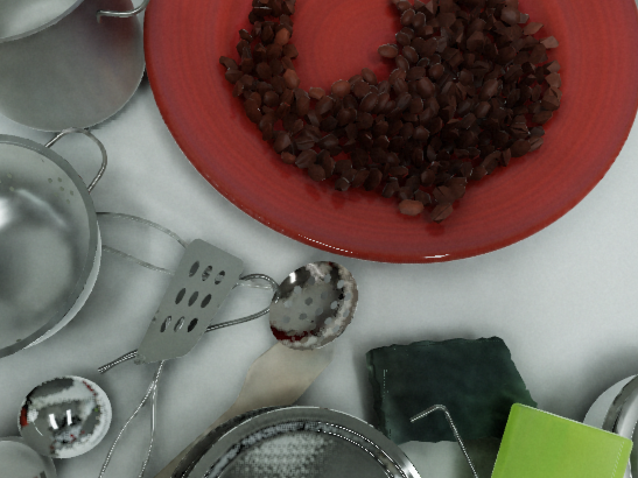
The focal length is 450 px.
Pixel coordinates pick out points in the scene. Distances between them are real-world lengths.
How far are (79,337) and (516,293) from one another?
218mm

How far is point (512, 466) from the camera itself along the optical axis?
0.17 m

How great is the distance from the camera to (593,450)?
16.5cm

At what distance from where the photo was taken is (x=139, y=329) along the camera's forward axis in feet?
0.70

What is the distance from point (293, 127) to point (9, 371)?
18.4 cm

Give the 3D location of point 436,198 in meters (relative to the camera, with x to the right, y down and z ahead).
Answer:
(0.056, -0.017, 0.224)

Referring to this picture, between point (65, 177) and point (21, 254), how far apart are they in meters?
0.05

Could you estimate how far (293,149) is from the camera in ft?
0.79

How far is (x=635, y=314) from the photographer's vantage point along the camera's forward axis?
9.12 inches

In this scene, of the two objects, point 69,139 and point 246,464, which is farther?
point 69,139

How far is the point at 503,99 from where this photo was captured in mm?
268

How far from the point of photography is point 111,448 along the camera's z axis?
0.19 metres

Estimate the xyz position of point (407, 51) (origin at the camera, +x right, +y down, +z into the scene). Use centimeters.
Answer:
(4.7, -9.7, 26.8)

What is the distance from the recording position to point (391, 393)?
0.629 ft

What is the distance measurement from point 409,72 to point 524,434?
0.19 metres
